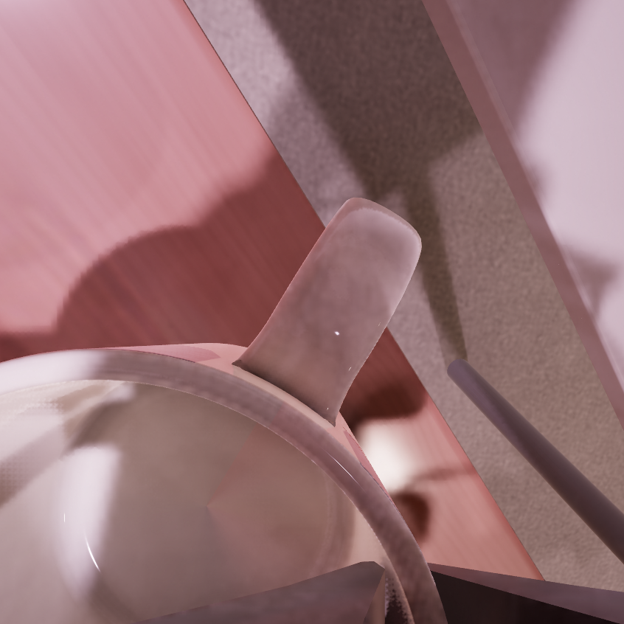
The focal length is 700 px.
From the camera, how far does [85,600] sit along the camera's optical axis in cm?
15.0

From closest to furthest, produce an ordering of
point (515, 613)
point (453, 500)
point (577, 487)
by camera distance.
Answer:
point (515, 613), point (453, 500), point (577, 487)

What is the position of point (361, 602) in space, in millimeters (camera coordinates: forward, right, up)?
(63, 4, -26)

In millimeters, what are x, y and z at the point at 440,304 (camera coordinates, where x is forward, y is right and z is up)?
(1114, 204, 11)

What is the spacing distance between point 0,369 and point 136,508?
0.08m

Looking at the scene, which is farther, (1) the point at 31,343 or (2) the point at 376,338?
(1) the point at 31,343

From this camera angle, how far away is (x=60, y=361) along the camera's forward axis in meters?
0.08

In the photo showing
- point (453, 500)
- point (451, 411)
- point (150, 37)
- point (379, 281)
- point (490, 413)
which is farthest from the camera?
point (451, 411)

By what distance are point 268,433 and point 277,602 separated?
90mm

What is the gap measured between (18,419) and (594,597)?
0.08m

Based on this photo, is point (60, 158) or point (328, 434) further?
point (60, 158)

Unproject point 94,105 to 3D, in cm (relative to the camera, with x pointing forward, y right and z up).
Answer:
(19.0, -6.0, 5.7)

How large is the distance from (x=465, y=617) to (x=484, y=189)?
3.376 feet

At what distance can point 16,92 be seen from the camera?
18.4 cm

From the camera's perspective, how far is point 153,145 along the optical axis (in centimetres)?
19.8

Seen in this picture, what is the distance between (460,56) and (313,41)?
76.9 cm

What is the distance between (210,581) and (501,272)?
1026mm

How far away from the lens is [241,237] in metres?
0.21

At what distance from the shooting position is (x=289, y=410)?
0.255 ft

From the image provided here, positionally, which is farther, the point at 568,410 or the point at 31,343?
the point at 568,410

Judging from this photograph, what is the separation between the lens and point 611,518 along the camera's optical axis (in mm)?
798

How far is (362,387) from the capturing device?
0.809 feet

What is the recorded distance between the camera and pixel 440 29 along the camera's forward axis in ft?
0.66
